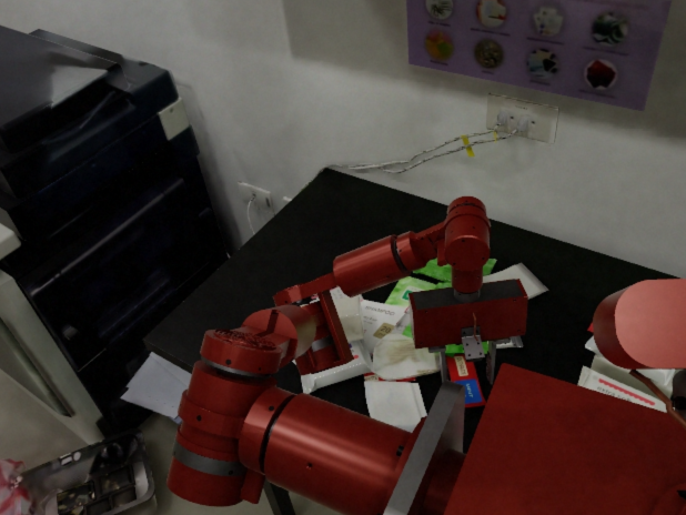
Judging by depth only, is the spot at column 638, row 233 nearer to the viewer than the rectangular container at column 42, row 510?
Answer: yes
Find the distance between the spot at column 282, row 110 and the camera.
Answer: Around 4.8ft.
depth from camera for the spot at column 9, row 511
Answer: 5.5ft.
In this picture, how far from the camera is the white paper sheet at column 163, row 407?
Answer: The white paper sheet at column 163, row 407 sits about 5.4ft away.
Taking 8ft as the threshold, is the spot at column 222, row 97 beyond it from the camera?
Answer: no
